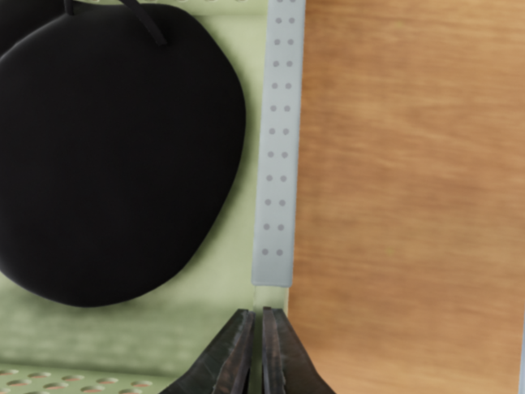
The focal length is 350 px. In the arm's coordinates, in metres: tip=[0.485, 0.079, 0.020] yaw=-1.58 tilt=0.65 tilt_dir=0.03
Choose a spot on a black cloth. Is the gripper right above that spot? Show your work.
Black cloth: pixel (126, 107)
Spot straight below the gripper: (268, 308)
Error right in the picture: about -0.065 m
Error up in the picture: about 0.085 m
Picture right, in the arm's axes = (cos(yaw), sin(yaw)) = (cos(-1.58), sin(-1.58)) = (-0.009, -1.000)
Picture up, in the arm's axes = (-sin(yaw), cos(yaw)) = (1.000, -0.009)
Move = error right * picture right + error up * picture up = -0.065 * (-0.009, -1.000) + 0.085 * (1.000, -0.009) = (0.086, 0.064) m
Goal = tip + move = (0.485, 0.079) + (0.086, 0.064) = (0.571, 0.143) m
Distance to move = sqrt(0.086^2 + 0.064^2) = 0.107 m
Lined up (within 0.02 m)? 0.107 >= 0.02, so no
